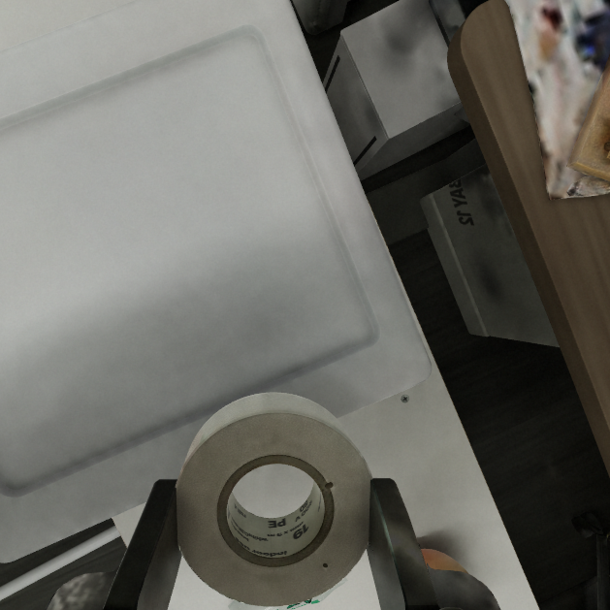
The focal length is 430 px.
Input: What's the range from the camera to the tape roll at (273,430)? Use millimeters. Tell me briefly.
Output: The tape roll at (273,430) sits 109 mm from the camera.
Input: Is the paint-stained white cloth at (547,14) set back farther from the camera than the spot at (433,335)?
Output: nope
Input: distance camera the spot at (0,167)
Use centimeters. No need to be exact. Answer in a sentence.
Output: The camera sees the spot at (0,167) at a depth of 16 cm.
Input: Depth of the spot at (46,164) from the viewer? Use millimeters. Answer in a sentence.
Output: Seen from the camera, the spot at (46,164) lies at a depth of 159 mm.
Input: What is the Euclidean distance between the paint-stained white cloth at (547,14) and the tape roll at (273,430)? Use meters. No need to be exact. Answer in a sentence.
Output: Measured point to point, the paint-stained white cloth at (547,14) and the tape roll at (273,430) are 0.52 m apart.
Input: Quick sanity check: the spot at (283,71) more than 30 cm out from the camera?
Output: nope
